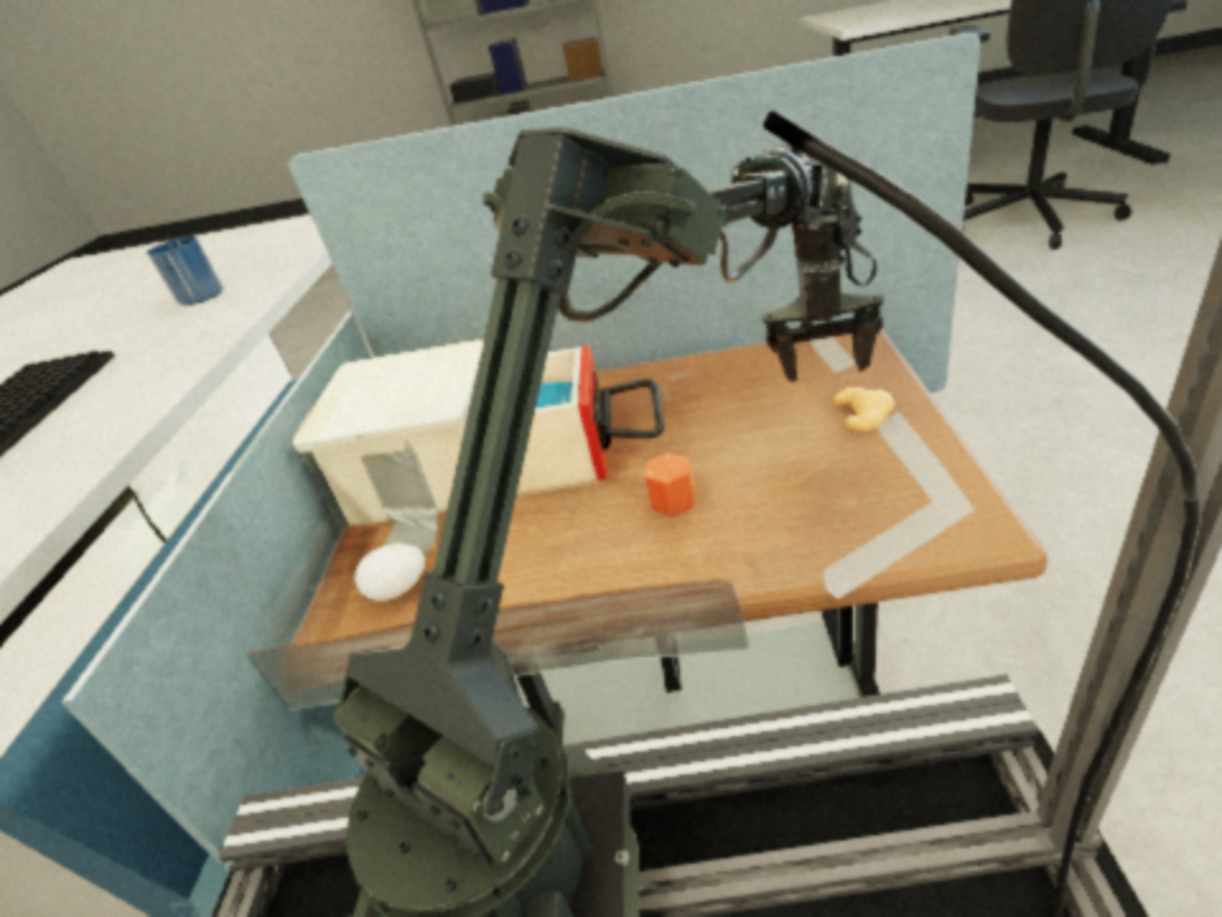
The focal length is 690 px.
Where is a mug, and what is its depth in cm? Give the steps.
Pixel: (192, 268)
Edges: (169, 242), (203, 302)
Span in pixels = sqrt((203 - 169)^2 + (302 - 242)^2) = 69 px
Actual span ≈ 12.4 cm
Depth = focal length * actual span / span in pixels = 690 * 12.4 / 69 = 124.0 cm
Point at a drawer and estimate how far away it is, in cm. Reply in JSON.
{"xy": [566, 439], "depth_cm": 63.7}
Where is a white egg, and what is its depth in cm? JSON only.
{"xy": [380, 576], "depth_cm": 55.6}
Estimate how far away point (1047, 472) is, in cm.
156.9
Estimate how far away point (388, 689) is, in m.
0.300
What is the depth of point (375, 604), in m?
0.581
